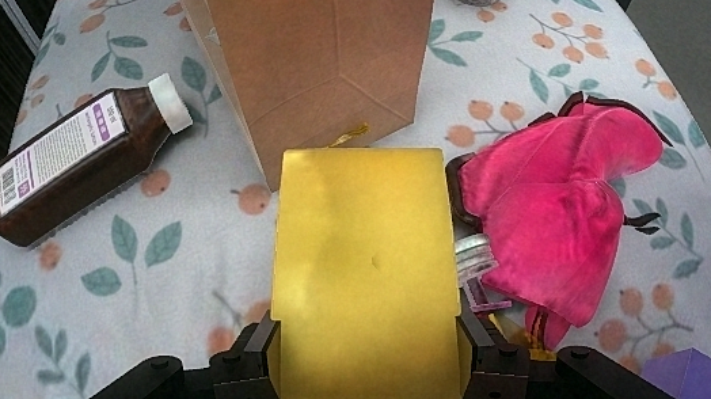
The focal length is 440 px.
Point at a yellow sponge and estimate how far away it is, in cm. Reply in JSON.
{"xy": [369, 253], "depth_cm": 14.6}
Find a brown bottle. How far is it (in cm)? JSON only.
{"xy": [133, 117], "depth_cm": 25.5}
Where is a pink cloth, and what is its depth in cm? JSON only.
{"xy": [539, 189], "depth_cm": 24.1}
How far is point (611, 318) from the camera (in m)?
0.245
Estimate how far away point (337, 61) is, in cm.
21.6
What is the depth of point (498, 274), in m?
0.231
